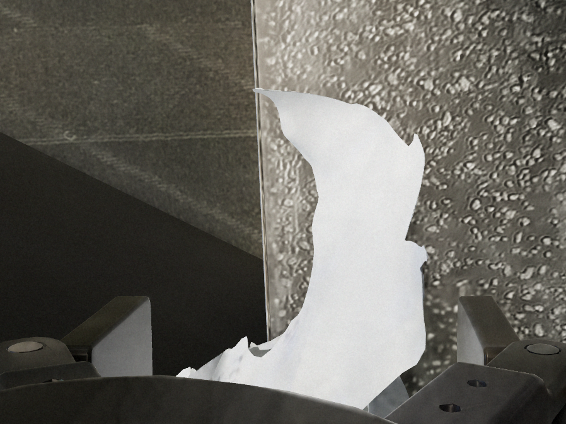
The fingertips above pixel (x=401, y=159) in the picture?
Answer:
No.
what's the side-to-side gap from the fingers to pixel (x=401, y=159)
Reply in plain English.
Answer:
22 millimetres to the right, more or less.
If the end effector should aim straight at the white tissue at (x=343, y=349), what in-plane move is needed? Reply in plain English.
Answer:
7 millimetres to the right and 11 millimetres down to line up with the white tissue at (x=343, y=349).
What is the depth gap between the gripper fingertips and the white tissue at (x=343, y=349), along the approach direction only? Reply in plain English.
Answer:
29 millimetres forward.
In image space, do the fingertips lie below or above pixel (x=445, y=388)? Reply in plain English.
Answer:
In the photo, the fingertips are above pixel (x=445, y=388).
